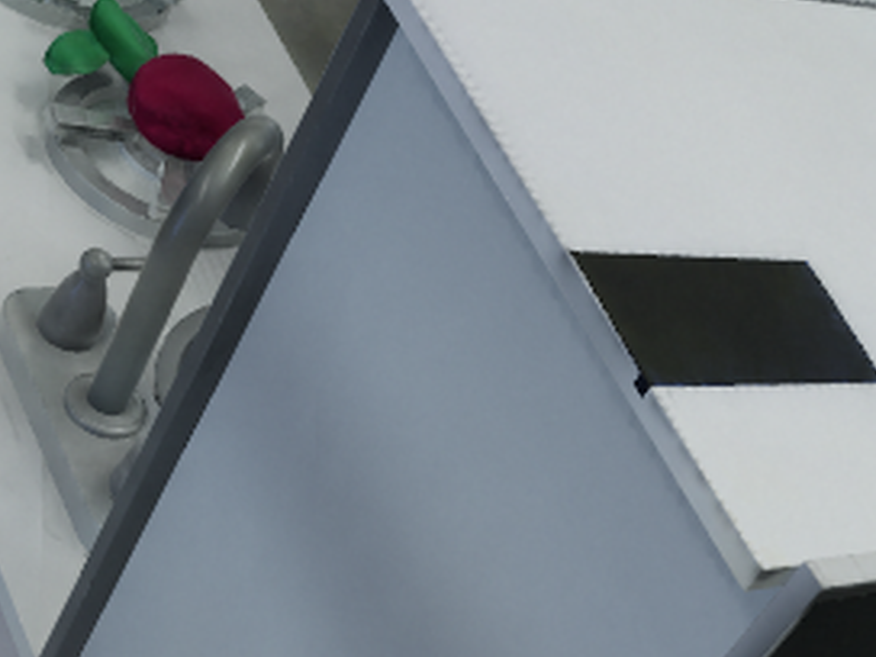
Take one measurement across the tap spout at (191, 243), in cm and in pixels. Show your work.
Actual size ≈ 15.7 cm
Edges: (87, 400), (274, 119)
Size in the image = √((274 - 87)² + (400 - 119)²) = 338 px
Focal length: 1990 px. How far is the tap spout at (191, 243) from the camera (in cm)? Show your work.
Depth = focal length × actual size / size in the image = 1990 × 15.7 / 338 = 92.4 cm
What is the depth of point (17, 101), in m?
1.069
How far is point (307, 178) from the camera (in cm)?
66.4
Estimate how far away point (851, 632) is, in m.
0.517
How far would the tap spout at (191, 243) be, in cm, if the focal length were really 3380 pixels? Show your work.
Depth = focal length × actual size / size in the image = 3380 × 15.7 / 338 = 157.0 cm
